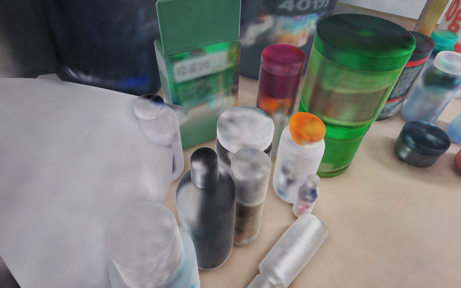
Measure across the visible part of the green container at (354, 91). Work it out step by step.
Real size ~ 8.6 cm
Edges: (304, 80), (387, 99)
Size in the image = sqrt((387 - 304)**2 + (99 - 80)**2) = 85 px
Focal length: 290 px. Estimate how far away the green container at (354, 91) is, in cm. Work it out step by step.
Distance from the camera = focal length * real size / size in the image = 290 * 8.6 / 85 = 29.3 cm
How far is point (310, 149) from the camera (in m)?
0.284
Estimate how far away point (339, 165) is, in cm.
35.9
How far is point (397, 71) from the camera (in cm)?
27.0
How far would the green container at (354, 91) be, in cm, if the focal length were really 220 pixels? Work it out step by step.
Distance from the camera = focal length * real size / size in the image = 220 * 8.6 / 85 = 22.3 cm
